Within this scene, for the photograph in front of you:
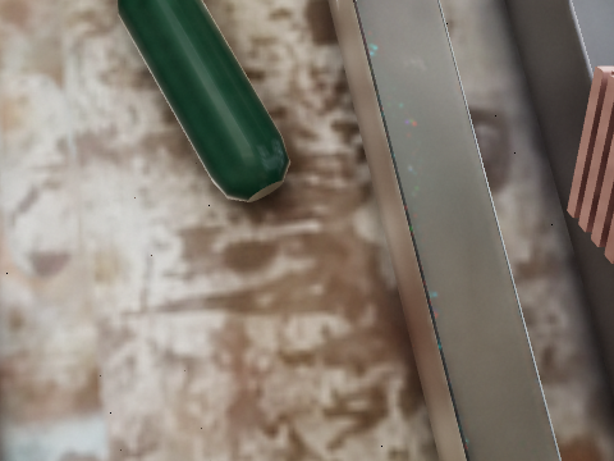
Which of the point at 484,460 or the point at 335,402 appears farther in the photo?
the point at 335,402

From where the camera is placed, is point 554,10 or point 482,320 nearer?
point 482,320

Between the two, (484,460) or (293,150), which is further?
(293,150)

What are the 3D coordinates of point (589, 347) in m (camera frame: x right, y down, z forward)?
(0.072, 0.030, 0.194)

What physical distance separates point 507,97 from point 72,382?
5.40 inches

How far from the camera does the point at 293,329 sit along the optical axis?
0.194 meters

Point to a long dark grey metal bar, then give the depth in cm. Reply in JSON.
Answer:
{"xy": [406, 41], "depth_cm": 16.2}

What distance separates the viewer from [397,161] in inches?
6.24

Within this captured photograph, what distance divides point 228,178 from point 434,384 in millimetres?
68

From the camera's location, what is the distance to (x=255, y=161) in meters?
0.178

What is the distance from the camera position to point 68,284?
0.640ft

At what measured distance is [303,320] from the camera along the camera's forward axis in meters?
0.194

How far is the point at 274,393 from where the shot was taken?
0.192m

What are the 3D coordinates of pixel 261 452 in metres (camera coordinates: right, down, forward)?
(-0.012, 0.056, 0.190)

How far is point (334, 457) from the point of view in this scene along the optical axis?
0.622 feet

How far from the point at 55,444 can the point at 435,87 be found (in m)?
0.129

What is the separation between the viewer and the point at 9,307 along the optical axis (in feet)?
0.637

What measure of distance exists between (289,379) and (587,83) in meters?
0.100
